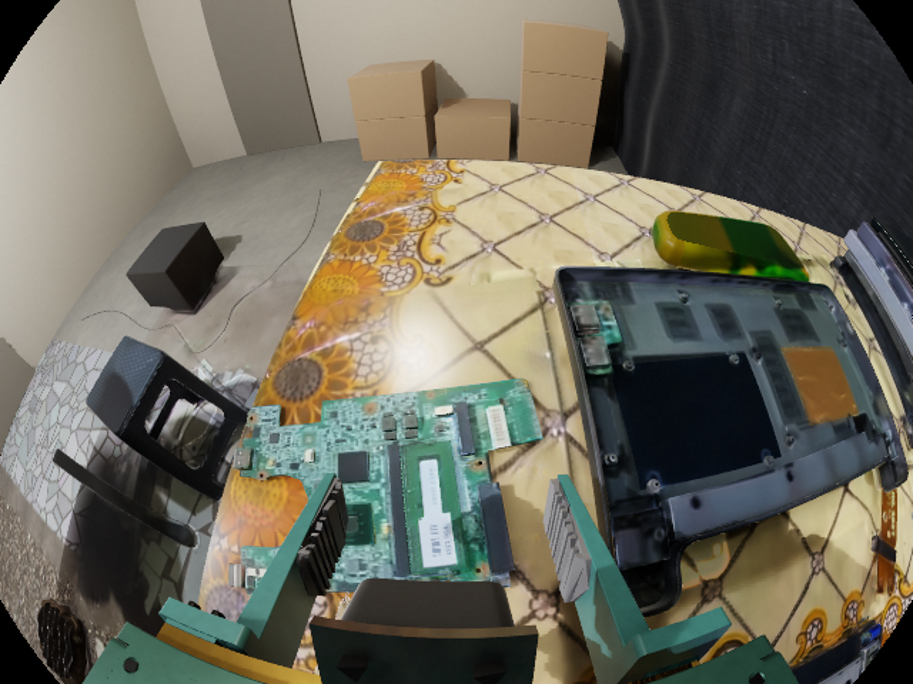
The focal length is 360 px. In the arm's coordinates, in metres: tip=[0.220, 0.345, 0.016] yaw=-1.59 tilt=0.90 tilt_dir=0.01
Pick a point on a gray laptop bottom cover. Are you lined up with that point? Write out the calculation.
Gray laptop bottom cover: at (701, 452)
Going straight down, the gripper lands at: (451, 518)
Offset right in the picture ≈ 0.126 m
Offset up in the picture ≈ 0.014 m
Picture right, in the arm's axes = (cos(yaw), sin(yaw)) = (cos(-1.59), sin(-1.59)) = (-0.019, -1.000)
Picture up, in the arm's axes = (-sin(yaw), cos(yaw)) = (1.000, -0.019)
Move = offset right × picture right + offset up × picture up = 0.126 × (-0.019, -1.000) + 0.014 × (1.000, -0.019) = (0.012, -0.126) m
New position = tip + move = (0.220, 0.345) + (0.012, -0.126) = (0.232, 0.219) m
Length of the move = √(0.012² + (-0.126)²) = 0.127 m
Lined up (within 0.02 m)? 0.127 ≥ 0.02, so no
